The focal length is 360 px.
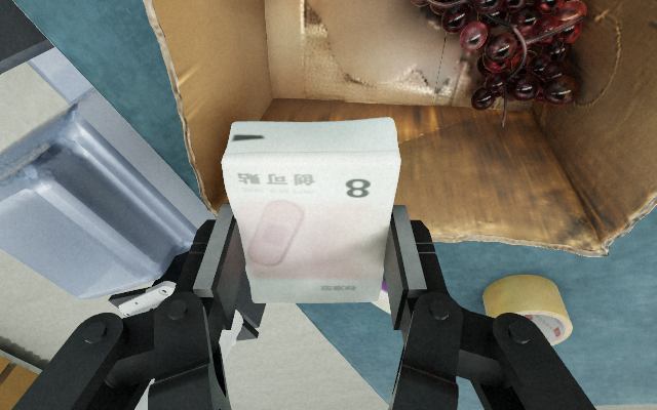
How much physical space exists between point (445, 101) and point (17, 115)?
1.639 meters

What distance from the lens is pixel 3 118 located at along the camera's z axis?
53.78 inches

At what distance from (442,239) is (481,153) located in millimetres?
90

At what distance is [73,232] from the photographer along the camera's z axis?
473mm

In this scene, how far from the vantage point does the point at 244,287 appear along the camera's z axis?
24.94 inches

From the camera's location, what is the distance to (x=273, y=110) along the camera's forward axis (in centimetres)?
31.3

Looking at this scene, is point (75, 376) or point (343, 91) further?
point (343, 91)

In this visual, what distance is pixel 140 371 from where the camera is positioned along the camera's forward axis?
0.312 ft

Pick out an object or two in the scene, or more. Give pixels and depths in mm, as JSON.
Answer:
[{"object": "white box", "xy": [299, 237], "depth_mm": 124}, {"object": "dark red grapes", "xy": [557, 32], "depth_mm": 237}]

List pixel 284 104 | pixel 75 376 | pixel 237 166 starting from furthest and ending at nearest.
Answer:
pixel 284 104 > pixel 237 166 > pixel 75 376

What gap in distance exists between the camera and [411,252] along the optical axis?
0.358 feet

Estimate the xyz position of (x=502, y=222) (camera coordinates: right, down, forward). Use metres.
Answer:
(0.100, 0.010, 0.210)

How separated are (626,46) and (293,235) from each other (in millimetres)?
213

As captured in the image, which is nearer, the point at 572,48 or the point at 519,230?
the point at 519,230

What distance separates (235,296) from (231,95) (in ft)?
0.508

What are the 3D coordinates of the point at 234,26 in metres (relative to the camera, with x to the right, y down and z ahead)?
(-0.058, -0.110, 0.224)

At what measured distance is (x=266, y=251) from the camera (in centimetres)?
12.9

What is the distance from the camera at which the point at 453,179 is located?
0.773ft
